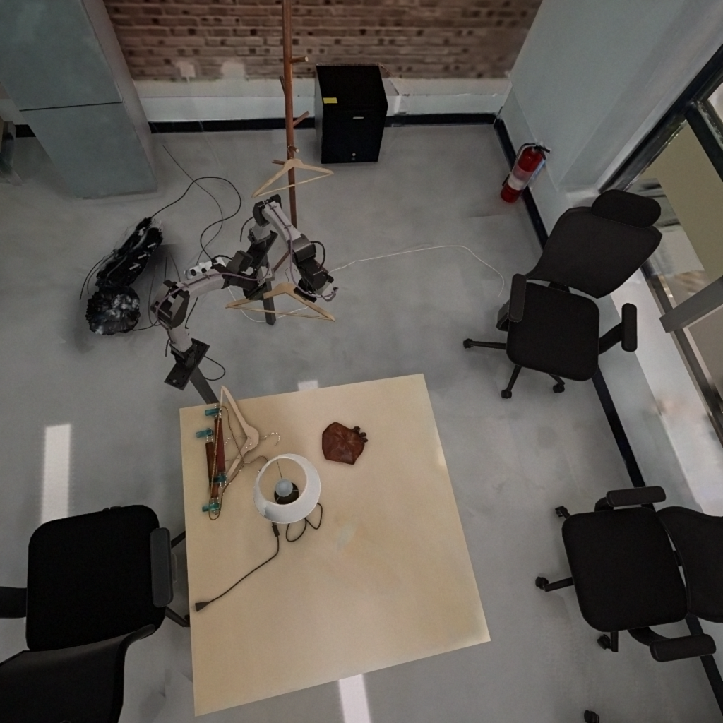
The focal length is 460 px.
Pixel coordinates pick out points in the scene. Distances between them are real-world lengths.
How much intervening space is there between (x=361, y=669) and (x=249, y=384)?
1.54m

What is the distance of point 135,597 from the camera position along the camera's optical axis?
1744 mm

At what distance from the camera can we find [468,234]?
3.17 meters

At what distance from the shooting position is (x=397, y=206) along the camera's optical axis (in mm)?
3192

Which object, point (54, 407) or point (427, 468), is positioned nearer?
point (427, 468)

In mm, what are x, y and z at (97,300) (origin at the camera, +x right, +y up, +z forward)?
(-1482, 343, 2576)

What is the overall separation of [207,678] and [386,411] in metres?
1.07

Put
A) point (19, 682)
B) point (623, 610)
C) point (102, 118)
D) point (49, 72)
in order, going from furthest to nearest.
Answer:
1. point (102, 118)
2. point (49, 72)
3. point (623, 610)
4. point (19, 682)

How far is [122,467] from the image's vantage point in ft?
7.73

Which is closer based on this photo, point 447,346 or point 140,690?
point 140,690

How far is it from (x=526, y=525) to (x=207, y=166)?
302.7 centimetres

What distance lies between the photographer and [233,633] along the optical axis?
150.8 centimetres

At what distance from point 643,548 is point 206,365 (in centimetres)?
237.6

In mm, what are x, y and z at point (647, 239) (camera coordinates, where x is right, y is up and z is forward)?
(1326, 564, 2123)

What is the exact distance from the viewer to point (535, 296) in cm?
246.8

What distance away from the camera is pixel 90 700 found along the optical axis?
1.27m

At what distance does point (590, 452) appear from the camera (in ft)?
8.77
